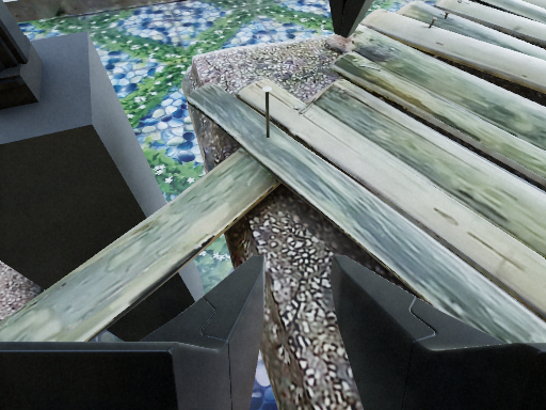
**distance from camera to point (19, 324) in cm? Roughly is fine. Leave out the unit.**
14

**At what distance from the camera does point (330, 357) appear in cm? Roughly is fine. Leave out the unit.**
15

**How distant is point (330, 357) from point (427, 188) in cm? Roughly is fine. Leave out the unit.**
9

